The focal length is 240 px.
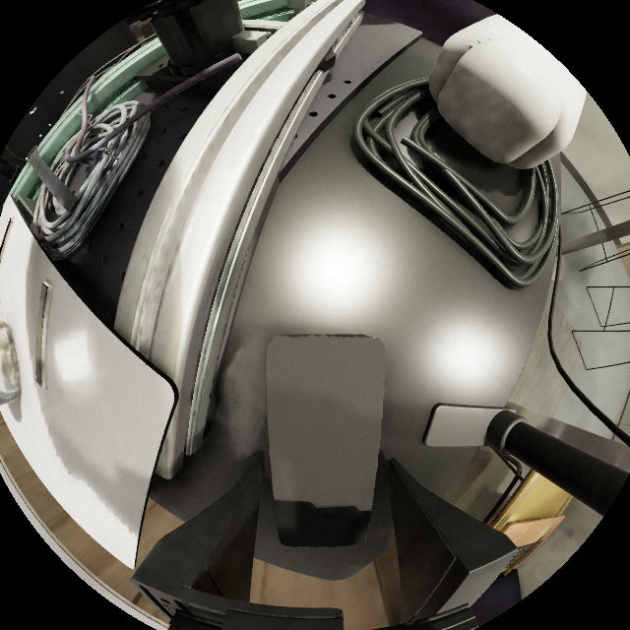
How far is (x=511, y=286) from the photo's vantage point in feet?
0.424

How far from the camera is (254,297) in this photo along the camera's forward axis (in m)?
0.129

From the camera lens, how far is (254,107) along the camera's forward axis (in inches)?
3.08

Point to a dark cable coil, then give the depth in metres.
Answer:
(427, 195), 0.120 metres

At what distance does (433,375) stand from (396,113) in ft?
0.566

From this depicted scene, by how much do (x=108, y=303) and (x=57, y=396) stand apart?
0.228 ft

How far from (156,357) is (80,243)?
141 mm

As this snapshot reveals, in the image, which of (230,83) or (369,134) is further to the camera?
(369,134)

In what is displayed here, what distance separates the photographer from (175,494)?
126mm

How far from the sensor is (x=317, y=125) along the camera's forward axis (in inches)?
4.73

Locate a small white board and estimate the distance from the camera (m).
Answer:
[105,436], 0.068 m

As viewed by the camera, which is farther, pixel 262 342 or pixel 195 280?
pixel 262 342

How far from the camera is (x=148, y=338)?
3.39 inches

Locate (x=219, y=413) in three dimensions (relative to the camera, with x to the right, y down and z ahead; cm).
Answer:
(-5.7, 5.8, 12.7)

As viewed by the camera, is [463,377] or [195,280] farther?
[463,377]

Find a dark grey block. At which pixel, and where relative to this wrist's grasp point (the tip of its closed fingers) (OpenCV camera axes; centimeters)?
(333,418), offset (0.3, -3.6, -0.9)

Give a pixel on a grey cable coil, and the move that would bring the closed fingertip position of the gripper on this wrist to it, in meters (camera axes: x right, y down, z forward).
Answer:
[119, 162], offset (-0.142, -0.187, -0.001)

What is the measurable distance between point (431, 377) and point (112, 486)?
0.610 ft

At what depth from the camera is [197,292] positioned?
0.077m

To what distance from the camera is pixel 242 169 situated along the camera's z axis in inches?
3.07

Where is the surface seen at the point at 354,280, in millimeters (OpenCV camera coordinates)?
(22, -19, 129)
